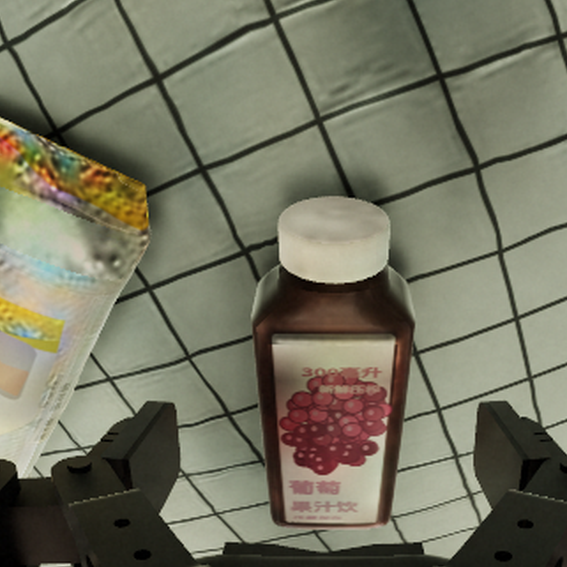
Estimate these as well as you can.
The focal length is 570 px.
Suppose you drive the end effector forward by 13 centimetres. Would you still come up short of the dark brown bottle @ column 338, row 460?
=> No.
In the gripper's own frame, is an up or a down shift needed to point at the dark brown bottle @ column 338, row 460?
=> Down.
